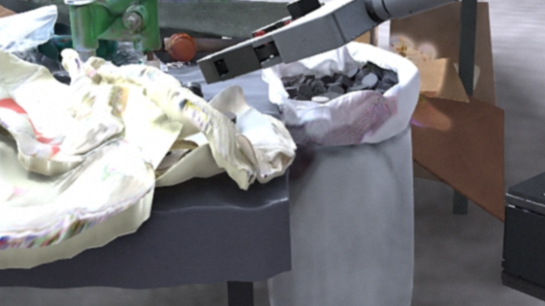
Calculate the distance from the spot at [60, 173] to the green hand press at [131, 11]. In m, please. -> approximately 0.39 meters
does the camera sit more than 2 meters from the green hand press at [131, 11]
Write 1 for yes and 0 for no. -> 0
Quick check: how far is the spot at [105, 10] from the spot at [215, 254], in m? -> approximately 0.52 meters
Estimate the extra distance from the camera to the spot at [472, 66] compared with the spot at [60, 173]. In m, please. -> approximately 1.16 meters
How far from the spot at [175, 189] is the spot at [472, 66], in m? -> approximately 1.34 meters
